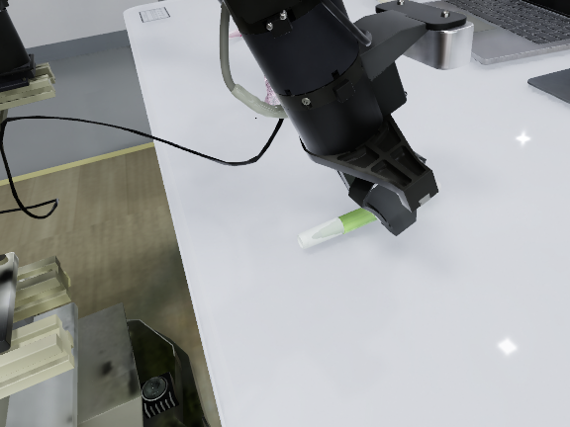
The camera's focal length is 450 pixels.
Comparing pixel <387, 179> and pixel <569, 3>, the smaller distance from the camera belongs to pixel <387, 179>.
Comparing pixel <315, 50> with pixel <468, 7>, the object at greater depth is pixel <468, 7>.
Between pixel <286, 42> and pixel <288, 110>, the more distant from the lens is pixel <288, 110>.
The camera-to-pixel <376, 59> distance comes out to ten inches.
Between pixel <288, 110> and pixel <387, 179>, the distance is three inches.
